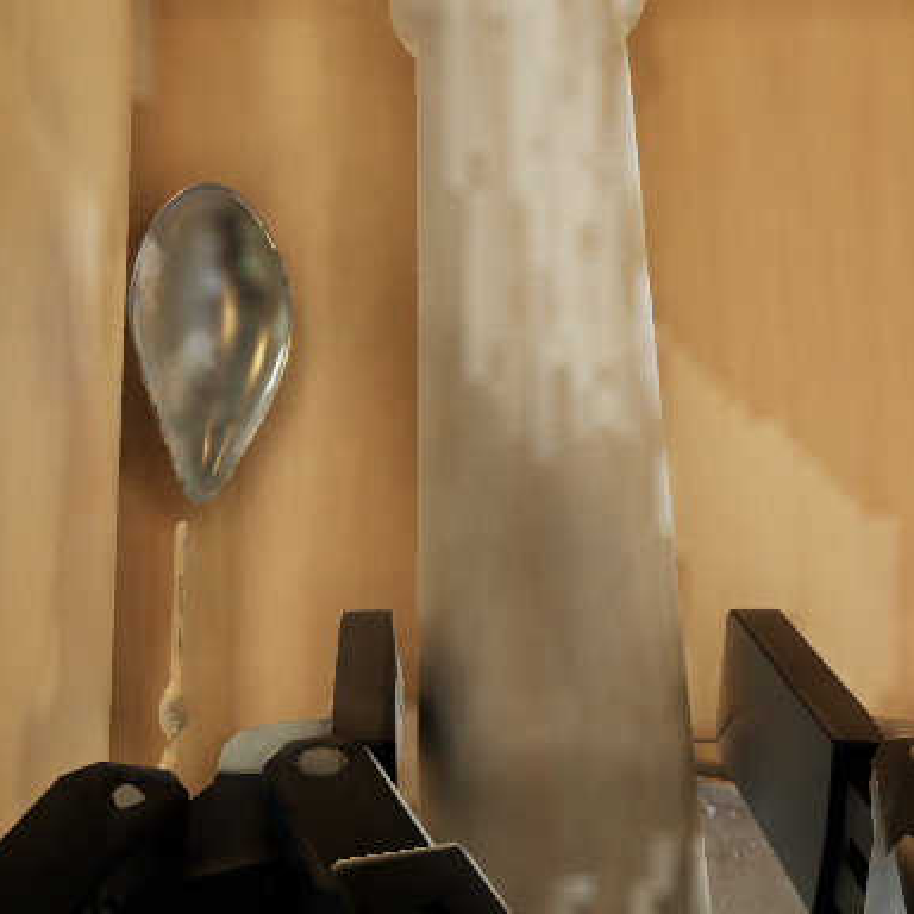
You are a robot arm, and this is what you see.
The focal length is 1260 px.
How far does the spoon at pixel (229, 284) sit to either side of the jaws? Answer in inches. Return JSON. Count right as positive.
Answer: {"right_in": -1.9}
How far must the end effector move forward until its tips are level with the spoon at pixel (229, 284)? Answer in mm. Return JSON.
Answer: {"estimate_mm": 50}
